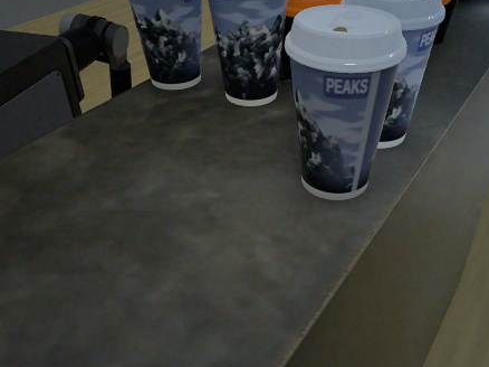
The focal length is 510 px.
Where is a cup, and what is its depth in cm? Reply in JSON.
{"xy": [166, 15], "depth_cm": 54.2}
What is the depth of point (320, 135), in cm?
39.6
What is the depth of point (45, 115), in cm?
102.7
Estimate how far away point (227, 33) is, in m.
0.518
